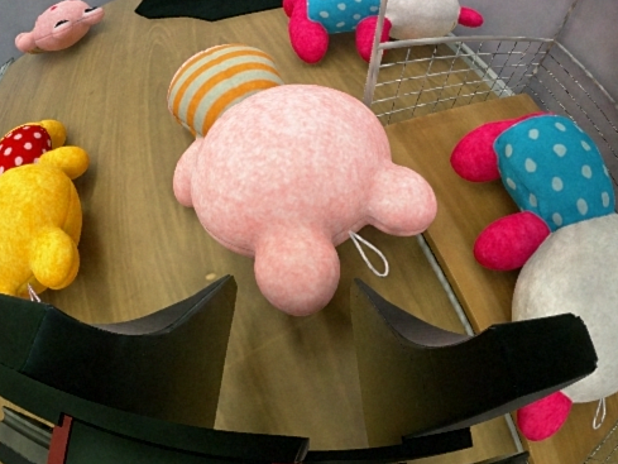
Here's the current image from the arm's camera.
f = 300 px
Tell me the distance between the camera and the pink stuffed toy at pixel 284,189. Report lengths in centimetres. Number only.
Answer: 11.8
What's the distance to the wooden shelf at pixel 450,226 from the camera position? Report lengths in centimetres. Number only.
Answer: 16.9
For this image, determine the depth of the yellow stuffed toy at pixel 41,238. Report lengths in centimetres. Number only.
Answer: 13.1
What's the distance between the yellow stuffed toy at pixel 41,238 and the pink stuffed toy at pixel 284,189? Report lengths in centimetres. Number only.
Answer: 15.3
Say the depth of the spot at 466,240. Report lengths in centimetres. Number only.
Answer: 16.5
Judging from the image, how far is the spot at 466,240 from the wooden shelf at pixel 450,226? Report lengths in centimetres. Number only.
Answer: 1.3
